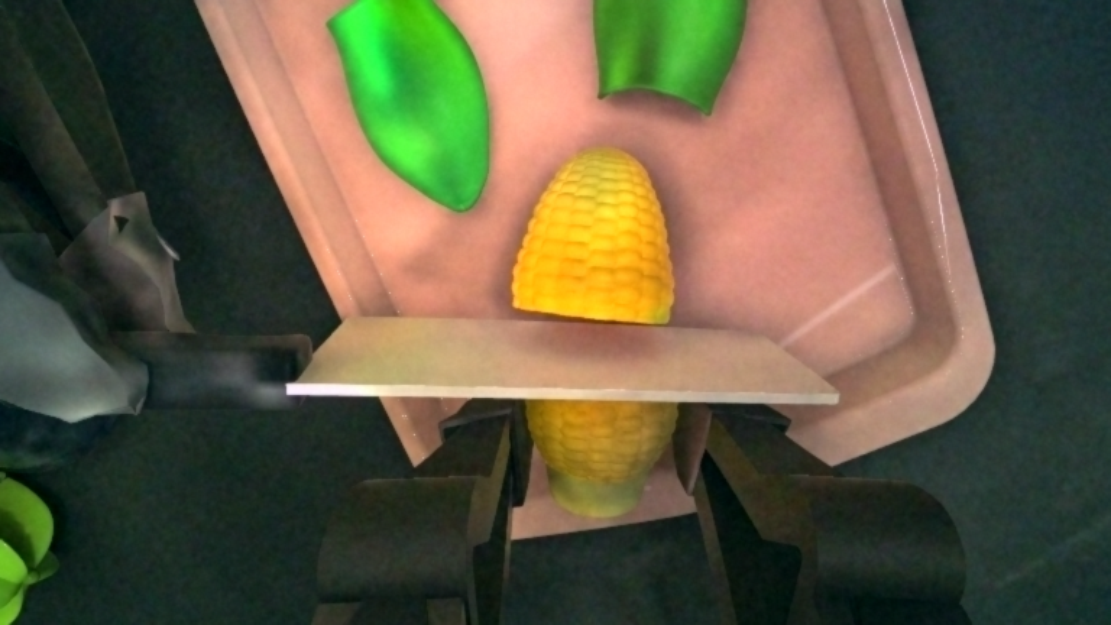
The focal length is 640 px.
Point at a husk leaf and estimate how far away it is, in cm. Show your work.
Location: (402, 57)
Edges: (359, 123), (483, 82)
Size in the image = √((483 − 359)² + (123 − 82)²) = 131 px
Physical size ≈ 3.4 cm
Distance from the camera = focal length × physical size ÷ size in the image = 640 × 3.4 ÷ 131 = 16.6 cm
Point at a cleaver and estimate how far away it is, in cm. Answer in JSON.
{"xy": [249, 375], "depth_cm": 11.3}
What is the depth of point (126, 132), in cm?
18.9
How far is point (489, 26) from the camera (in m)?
0.160
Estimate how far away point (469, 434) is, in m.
0.124
